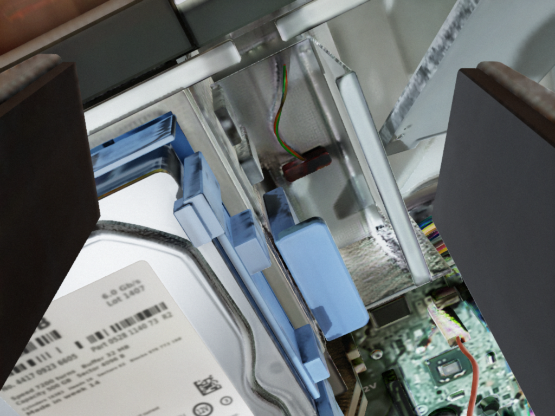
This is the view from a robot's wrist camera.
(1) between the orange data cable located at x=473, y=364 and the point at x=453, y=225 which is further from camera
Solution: the orange data cable located at x=473, y=364
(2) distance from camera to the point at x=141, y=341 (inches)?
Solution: 6.4 in
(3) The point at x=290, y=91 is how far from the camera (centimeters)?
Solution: 23.1 cm
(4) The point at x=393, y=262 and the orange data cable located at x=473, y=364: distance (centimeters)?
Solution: 7.9 cm
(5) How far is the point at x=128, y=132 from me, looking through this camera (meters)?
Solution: 0.161 m
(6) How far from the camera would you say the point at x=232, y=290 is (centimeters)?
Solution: 16.3 cm
